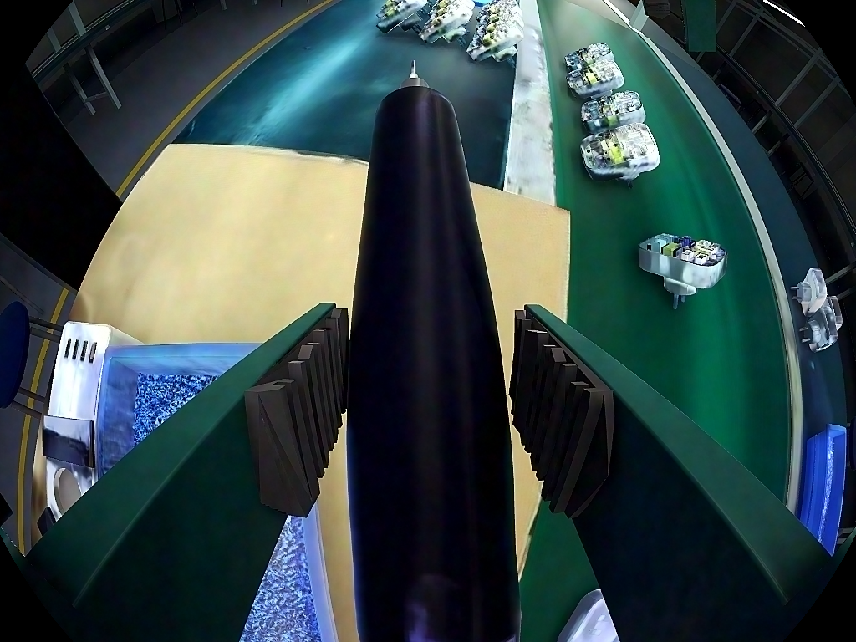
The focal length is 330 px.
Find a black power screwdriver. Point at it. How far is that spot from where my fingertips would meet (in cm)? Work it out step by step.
Where the fingertips would meet: pixel (429, 352), depth ≈ 8.1 cm
Black power screwdriver: pixel (446, 573), depth ≈ 4.8 cm
Forward = object depth - fingertip depth = 4.8 - 8.1 = -3.3 cm
Right of the fingertips ≈ 0.3 cm
Down from the fingertips ≈ 3.9 cm
Distance = √(forward² + right² + down²) = √((-3.3)² + 0.3² + 3.9²) = 5.1 cm
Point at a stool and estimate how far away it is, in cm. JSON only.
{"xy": [58, 338], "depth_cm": 52.1}
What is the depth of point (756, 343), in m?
0.261
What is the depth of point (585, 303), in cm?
24.3
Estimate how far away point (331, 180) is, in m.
0.247
